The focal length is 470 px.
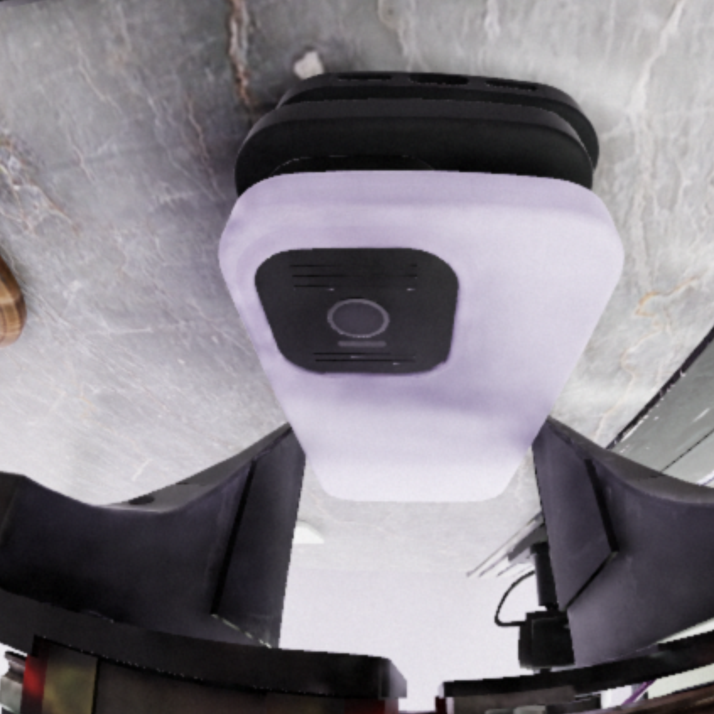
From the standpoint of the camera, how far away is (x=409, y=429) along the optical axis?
0.430 feet

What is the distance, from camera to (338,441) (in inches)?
5.55

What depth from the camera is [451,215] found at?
0.07 m

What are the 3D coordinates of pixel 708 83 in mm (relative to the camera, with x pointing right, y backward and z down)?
(81, -76, -68)

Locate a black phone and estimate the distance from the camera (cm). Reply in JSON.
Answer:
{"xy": [399, 80], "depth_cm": 8.5}

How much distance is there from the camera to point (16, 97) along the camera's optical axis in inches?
3.60

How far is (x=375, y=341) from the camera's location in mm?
96

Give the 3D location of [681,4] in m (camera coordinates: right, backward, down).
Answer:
(0.066, -0.063, -0.079)

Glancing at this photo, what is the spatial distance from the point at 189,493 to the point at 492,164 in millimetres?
86

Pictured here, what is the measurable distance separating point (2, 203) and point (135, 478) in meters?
0.27

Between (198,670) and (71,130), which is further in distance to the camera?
(71,130)

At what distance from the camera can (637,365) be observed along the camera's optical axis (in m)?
0.17

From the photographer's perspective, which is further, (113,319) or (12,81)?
(113,319)

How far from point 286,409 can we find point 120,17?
0.11 m

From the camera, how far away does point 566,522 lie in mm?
107

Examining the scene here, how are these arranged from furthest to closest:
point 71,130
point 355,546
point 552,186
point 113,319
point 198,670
point 355,546 > point 113,319 > point 71,130 > point 552,186 > point 198,670

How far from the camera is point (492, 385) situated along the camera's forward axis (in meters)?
0.11

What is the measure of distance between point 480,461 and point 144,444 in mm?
219
